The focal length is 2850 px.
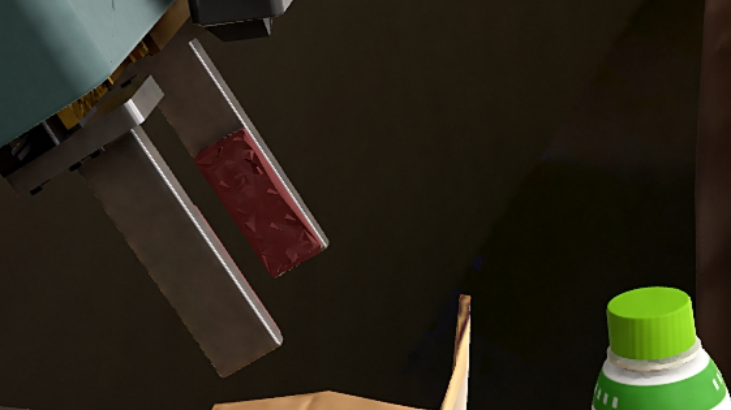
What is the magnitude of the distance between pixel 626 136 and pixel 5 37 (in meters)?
1.655

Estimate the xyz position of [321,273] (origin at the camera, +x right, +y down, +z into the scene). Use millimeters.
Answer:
(-39, 60, 2484)

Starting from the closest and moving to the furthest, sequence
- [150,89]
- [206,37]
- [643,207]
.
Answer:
[150,89]
[643,207]
[206,37]

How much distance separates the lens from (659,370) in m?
1.034

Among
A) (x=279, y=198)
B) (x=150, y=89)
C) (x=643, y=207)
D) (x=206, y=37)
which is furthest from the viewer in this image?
(x=206, y=37)

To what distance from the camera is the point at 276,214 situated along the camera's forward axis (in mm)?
774

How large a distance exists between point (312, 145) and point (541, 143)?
22.1cm

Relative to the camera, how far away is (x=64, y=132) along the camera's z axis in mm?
682

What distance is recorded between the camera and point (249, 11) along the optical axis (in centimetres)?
71.1

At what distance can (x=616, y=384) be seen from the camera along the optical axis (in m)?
1.037

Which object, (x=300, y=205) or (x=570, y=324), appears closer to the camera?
(x=300, y=205)

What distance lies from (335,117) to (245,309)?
171.7 centimetres

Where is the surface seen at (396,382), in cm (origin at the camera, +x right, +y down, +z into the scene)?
(2.7, 15.4, 248.6)

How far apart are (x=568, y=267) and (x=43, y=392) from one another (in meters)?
0.598

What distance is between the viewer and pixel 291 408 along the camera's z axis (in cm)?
94.3

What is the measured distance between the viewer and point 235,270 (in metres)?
0.704

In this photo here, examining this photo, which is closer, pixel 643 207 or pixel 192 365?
pixel 643 207

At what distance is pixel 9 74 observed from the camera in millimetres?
656

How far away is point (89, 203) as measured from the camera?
258.7cm

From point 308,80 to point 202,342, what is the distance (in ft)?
5.630

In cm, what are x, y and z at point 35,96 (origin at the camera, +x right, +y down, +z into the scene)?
(-7.6, -2.5, 65.7)

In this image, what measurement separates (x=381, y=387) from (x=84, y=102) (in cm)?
182.2
